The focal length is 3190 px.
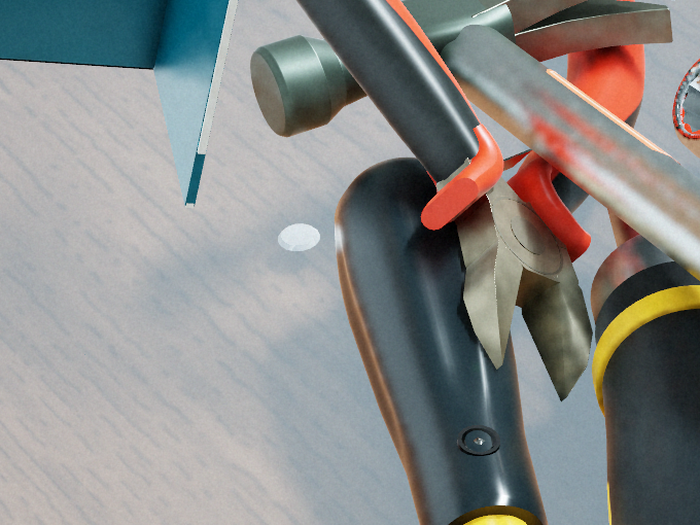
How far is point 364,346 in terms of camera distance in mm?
465

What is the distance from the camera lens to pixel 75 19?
0.295 metres

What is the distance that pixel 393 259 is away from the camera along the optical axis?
0.463 m

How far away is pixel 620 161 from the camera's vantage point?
1.482ft

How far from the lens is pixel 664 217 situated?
437mm

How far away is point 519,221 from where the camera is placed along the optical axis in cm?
46.4

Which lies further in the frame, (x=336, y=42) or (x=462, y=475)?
(x=336, y=42)

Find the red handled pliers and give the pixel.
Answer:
(533, 269)

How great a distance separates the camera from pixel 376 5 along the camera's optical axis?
1.541 ft

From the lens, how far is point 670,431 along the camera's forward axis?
0.420 m

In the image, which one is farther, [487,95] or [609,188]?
[487,95]

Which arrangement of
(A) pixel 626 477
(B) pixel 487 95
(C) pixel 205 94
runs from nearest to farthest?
(C) pixel 205 94 → (A) pixel 626 477 → (B) pixel 487 95

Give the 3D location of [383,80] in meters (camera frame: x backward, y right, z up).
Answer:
(-0.469, 0.005, 0.027)

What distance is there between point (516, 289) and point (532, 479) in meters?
0.031

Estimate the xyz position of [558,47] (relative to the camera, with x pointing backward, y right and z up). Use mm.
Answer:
(-509, 33, 34)

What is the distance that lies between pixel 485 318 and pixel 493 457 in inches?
0.94

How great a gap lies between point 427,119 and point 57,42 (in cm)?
17.5
